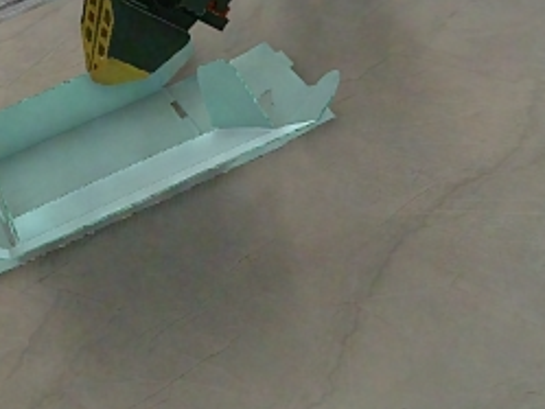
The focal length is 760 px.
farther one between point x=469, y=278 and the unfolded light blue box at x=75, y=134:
unfolded light blue box at x=75, y=134
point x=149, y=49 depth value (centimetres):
50
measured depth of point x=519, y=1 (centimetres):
61
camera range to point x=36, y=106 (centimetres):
52
